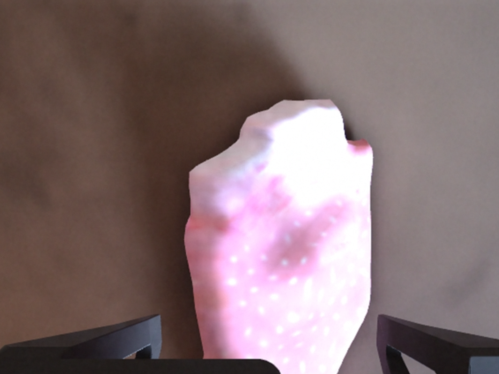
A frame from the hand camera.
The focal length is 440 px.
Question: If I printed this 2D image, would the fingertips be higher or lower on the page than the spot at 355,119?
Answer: In the 2D image, the fingertips appear lower than the spot at 355,119.

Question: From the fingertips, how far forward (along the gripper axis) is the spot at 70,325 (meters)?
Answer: The forward offset of the spot at 70,325 from the gripper's fingertips along the gripper's axis is 0.046 metres.

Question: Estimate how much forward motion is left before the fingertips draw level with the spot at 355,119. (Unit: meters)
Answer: The forward offset of the spot at 355,119 from the gripper's fingertips along the gripper's axis is 0.066 metres.

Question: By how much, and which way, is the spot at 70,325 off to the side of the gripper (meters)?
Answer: To line the gripper up with the spot at 70,325, it needs to move 0.105 metres to the left.

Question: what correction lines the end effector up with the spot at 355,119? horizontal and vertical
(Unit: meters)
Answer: The horizontal and vertical correction to target the spot at 355,119 is 0.045 metres to the right and 0.083 metres up.

